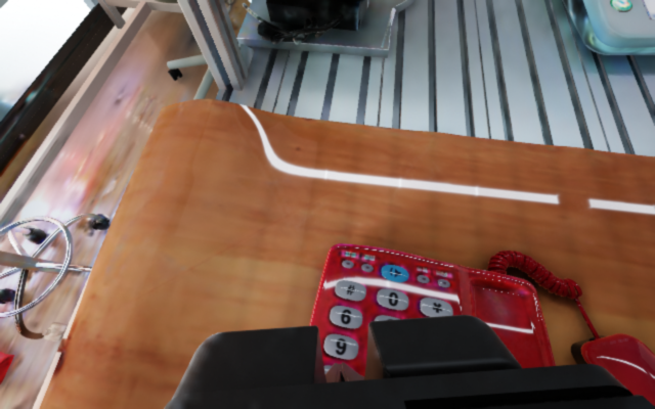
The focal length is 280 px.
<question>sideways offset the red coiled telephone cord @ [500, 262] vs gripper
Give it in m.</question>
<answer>right: 0.139</answer>
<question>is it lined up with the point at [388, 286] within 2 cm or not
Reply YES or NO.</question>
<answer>NO</answer>
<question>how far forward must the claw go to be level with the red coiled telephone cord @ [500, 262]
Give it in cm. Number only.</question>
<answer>9.0</answer>
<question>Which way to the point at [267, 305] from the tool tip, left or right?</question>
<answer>left</answer>
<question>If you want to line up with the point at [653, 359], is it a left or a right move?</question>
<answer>right</answer>
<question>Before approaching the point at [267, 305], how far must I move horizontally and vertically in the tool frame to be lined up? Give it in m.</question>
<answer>left: 0.054; down: 0.031</answer>
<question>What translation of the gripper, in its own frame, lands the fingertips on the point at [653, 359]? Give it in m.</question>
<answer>right: 0.217; down: 0.035; forward: 0.031</answer>
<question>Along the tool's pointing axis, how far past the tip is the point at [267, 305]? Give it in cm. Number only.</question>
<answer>8.9</answer>
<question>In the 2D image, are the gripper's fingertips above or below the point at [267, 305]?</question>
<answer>below</answer>
